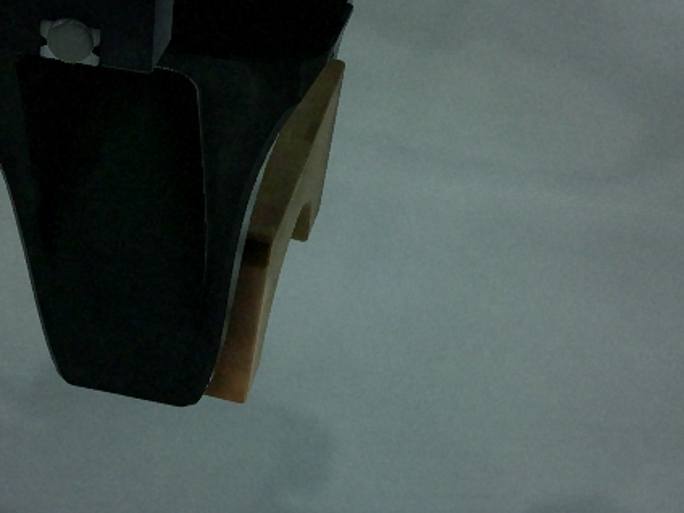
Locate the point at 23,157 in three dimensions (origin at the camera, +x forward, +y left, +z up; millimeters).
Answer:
(309, 43, 13)

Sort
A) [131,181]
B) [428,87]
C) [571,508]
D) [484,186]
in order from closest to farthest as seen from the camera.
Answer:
[131,181]
[571,508]
[484,186]
[428,87]

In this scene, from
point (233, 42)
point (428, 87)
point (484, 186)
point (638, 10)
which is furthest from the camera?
point (638, 10)

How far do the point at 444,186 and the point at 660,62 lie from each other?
0.10m

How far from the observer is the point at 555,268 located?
1.655ft

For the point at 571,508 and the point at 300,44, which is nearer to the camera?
the point at 300,44

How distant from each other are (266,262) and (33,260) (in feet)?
0.11

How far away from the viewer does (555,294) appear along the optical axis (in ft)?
1.63

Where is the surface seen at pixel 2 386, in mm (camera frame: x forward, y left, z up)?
(432, 64, -24)

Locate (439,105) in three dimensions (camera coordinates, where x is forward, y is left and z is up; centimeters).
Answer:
(55.7, -2.4, 3.6)

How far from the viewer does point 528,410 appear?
458 millimetres

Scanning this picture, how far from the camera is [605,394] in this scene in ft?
1.53

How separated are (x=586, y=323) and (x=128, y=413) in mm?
109

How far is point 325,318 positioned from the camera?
0.47 meters

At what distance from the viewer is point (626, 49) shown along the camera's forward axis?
60.1 centimetres

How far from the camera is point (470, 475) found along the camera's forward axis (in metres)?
0.44

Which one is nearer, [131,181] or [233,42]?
[233,42]

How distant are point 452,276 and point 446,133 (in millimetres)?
62

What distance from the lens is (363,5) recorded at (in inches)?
23.37

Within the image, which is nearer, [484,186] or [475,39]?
[484,186]

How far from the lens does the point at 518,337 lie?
18.85 inches

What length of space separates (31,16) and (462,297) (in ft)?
0.77
